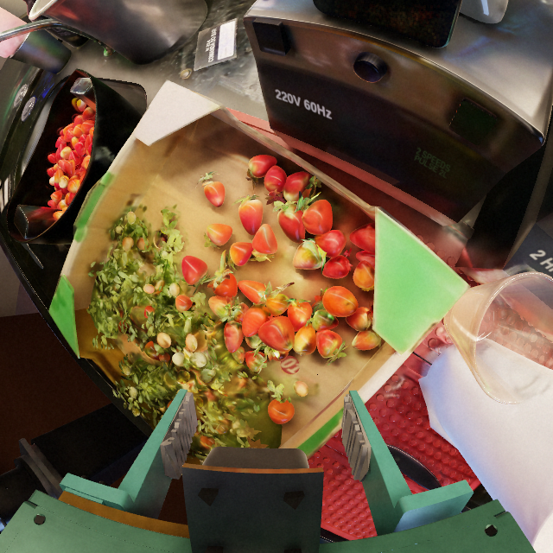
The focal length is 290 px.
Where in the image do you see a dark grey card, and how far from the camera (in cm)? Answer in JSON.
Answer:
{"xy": [219, 44], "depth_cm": 30.5}

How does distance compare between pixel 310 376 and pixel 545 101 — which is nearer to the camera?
pixel 545 101

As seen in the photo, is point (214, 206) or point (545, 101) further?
point (214, 206)

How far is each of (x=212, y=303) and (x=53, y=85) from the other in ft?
2.325

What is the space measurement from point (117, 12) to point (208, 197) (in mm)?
291

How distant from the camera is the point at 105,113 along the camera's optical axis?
30.5 cm

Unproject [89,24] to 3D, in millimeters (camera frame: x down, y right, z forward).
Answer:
(-328, -244, 213)

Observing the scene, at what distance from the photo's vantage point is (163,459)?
0.097 meters

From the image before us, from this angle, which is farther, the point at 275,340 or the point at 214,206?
the point at 214,206

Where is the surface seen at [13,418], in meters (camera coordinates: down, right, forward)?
(0.756, -1.400, 0.936)

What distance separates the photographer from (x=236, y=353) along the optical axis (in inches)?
10.90

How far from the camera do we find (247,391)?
0.912ft

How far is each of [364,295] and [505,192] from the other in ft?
0.550

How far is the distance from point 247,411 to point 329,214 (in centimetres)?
20.6

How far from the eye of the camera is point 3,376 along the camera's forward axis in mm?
1089

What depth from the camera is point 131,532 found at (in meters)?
0.049

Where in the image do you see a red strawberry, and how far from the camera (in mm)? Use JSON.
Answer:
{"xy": [191, 276], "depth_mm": 273}

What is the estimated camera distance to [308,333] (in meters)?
0.253

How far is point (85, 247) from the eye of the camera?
292 millimetres
